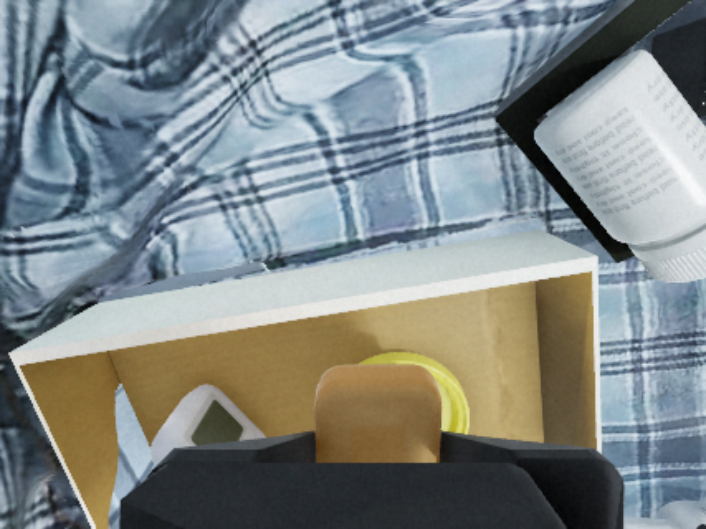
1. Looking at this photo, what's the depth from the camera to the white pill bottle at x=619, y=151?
10.1 centimeters.
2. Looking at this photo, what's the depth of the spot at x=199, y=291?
16.6 centimeters.
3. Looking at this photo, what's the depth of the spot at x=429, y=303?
17.1 centimeters.
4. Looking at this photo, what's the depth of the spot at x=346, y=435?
13.4 centimeters.
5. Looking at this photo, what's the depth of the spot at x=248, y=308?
13.3 centimeters.
